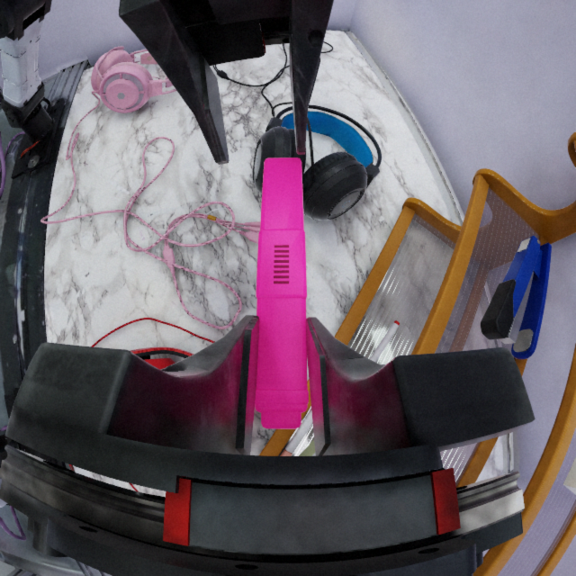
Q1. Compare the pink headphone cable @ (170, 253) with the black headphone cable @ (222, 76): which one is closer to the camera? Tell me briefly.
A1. The pink headphone cable, I think.

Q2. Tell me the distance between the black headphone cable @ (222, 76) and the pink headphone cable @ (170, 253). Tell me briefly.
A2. Around 39.1 cm.

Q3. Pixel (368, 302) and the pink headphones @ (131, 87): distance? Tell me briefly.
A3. About 53.0 cm apart.

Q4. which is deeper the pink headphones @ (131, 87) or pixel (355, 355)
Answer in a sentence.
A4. The pink headphones @ (131, 87), it's more distant.

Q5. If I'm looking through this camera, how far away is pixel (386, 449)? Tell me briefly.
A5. Around 3.4 cm.

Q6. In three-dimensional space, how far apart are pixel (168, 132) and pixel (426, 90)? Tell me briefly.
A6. Looks like 51.2 cm.

